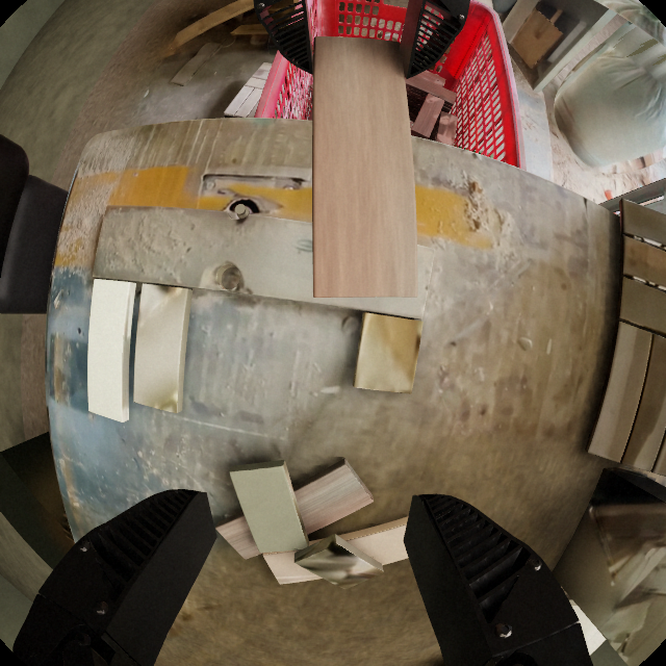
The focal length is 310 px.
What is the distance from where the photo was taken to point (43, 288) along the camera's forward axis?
0.932 ft

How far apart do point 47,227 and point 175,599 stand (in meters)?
0.435

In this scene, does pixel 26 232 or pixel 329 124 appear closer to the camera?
pixel 329 124

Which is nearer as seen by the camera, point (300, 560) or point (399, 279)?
point (399, 279)

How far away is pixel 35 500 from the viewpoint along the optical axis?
63.4 centimetres

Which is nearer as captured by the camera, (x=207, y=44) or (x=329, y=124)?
(x=329, y=124)

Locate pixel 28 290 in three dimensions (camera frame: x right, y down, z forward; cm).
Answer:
(-38.6, -5.3, 25.8)

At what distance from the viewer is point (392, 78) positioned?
0.120 meters

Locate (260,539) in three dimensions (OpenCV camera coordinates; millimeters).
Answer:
(-64, 184, 230)

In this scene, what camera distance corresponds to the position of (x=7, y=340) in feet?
3.354

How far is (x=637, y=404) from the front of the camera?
0.215 meters

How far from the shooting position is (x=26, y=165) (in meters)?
0.193

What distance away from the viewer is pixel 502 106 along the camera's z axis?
16.24 inches

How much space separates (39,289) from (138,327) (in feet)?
0.748

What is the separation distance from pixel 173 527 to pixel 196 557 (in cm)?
2.0

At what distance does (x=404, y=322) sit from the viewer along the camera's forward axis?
0.772 feet

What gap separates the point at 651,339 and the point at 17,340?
215.0 centimetres
